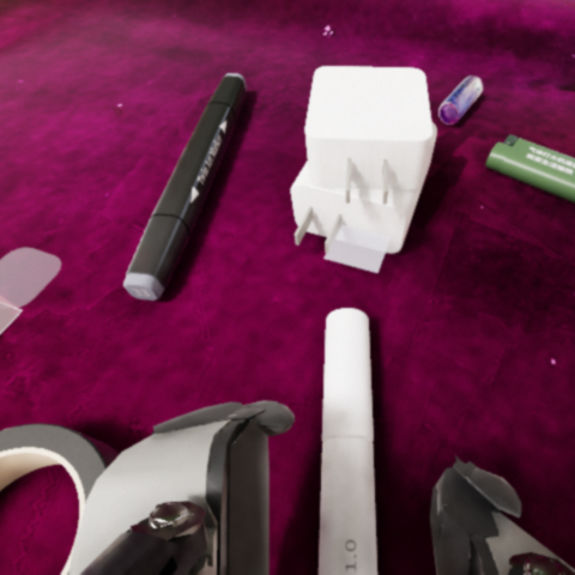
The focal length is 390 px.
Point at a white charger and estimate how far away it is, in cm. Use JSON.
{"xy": [375, 103], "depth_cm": 14.1}
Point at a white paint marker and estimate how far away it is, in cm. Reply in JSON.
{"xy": [340, 471], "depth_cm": 10.6}
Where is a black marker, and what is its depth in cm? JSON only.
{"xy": [219, 122], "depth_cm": 19.5}
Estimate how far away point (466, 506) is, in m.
0.08
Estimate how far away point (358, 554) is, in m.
0.10
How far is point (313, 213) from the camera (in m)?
0.16
